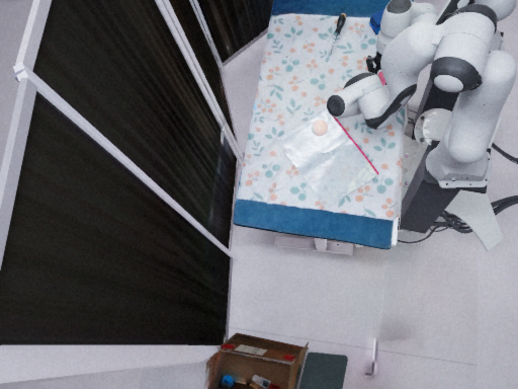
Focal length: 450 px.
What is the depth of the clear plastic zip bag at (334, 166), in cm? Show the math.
Real size ≈ 33.8 cm
Edges: (303, 122), (352, 191)
Apparent size = √((352 − 303)² + (191 − 122)²) = 85 px
Distance = focal length × real size / apparent size = 450 × 33.8 / 85 = 178.9 cm
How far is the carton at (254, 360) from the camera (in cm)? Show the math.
Real size ≈ 42.8 cm
Edges: (207, 360), (303, 360)
Apparent size = 303 − 207 = 96 px
Distance = focal length × real size / apparent size = 450 × 42.8 / 96 = 200.6 cm
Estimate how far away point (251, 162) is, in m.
1.781
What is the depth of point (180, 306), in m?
1.570
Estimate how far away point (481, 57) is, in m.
1.027
